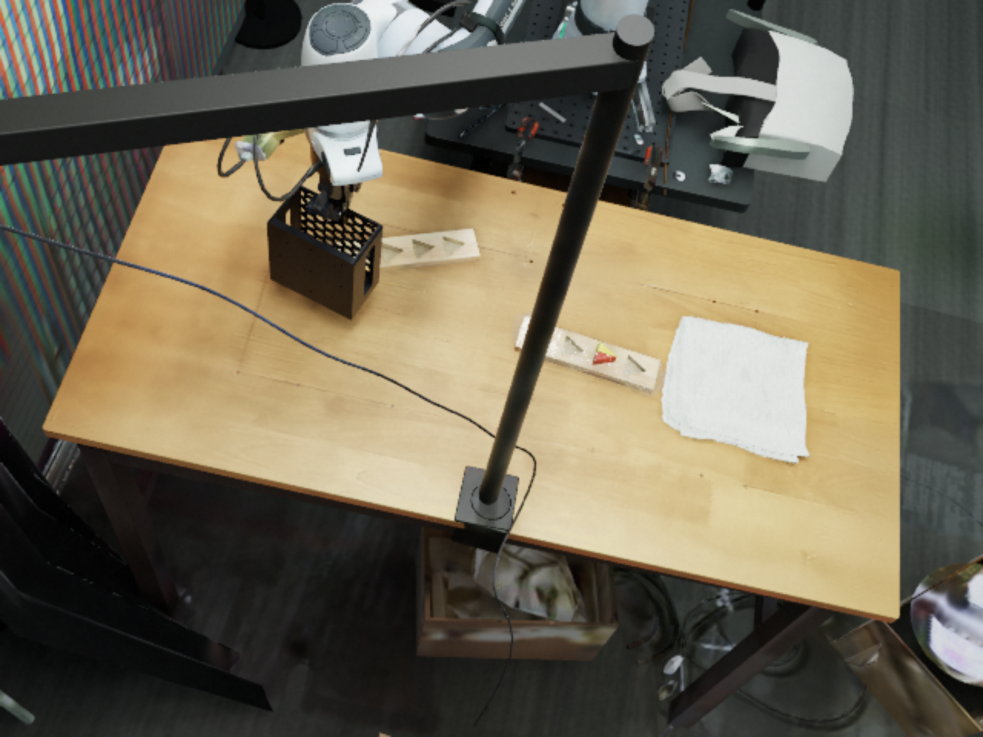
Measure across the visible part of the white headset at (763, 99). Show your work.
Actual size ~ 31.8 cm
Edges: (679, 70), (849, 130)
Apparent size = sqrt((849 - 679)**2 + (130 - 70)**2) = 180 px
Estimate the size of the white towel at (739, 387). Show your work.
Actual size ~ 21.1 cm
Edges: (666, 372), (804, 402)
Apparent size = sqrt((804 - 666)**2 + (402 - 372)**2) = 141 px
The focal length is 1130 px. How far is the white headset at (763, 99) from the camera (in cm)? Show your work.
Depth = focal length * actual size / apparent size = 1130 * 31.8 / 180 = 199.6 cm
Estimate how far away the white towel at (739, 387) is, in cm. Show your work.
Depth = focal length * actual size / apparent size = 1130 * 21.1 / 141 = 169.1 cm
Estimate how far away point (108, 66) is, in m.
2.098
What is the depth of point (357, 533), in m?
2.404
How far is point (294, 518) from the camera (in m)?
2.401
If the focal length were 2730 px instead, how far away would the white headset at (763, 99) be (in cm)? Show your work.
Depth = focal length * actual size / apparent size = 2730 * 31.8 / 180 = 482.3 cm
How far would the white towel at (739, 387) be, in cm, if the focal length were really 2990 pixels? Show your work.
Depth = focal length * actual size / apparent size = 2990 * 21.1 / 141 = 447.4 cm
